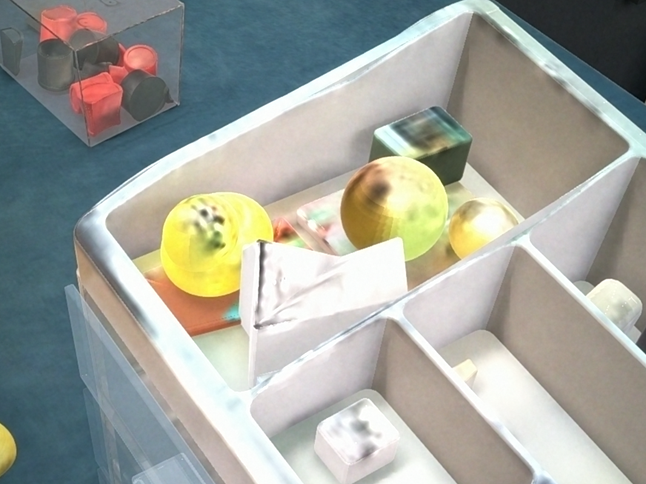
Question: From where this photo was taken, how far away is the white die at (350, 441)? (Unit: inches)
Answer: In camera coordinates, the white die at (350, 441) has a depth of 10.8 inches.

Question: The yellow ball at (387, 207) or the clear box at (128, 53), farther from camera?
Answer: Of the pair the yellow ball at (387, 207) and the clear box at (128, 53), the one farther out is the clear box.

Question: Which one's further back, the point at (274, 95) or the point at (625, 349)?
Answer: Comparing how far the point at (274, 95) and the point at (625, 349) are from the camera, the farther is the point at (274, 95).

